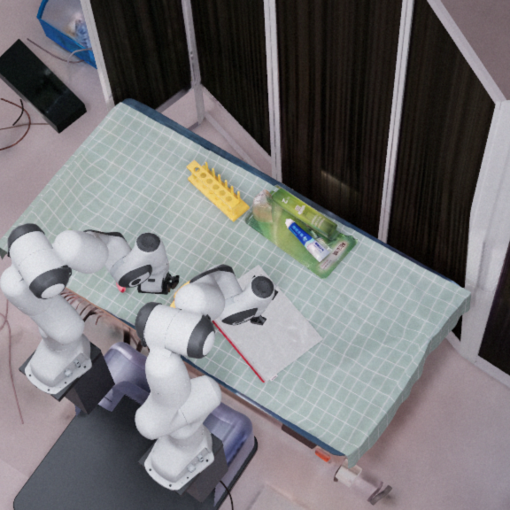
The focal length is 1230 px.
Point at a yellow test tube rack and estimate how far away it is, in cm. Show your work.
Location: (227, 206)
Edges: (189, 163), (243, 213)
Span in pixels = √((243 − 189)² + (213 − 163)²) = 74 px
Actual span ≈ 24.6 cm
Distance from the camera = focal length × actual span ÷ span in pixels = 1230 × 24.6 ÷ 74 = 408.9 cm
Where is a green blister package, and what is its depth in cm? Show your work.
Location: (270, 223)
Edges: (255, 196), (341, 260)
Span in pixels = √((341 − 255)² + (260 − 196)²) = 107 px
Actual span ≈ 36.1 cm
Distance from the camera = focal length × actual span ÷ span in pixels = 1230 × 36.1 ÷ 107 = 415.0 cm
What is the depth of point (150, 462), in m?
3.74
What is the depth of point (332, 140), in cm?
434.9
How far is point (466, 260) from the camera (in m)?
3.96
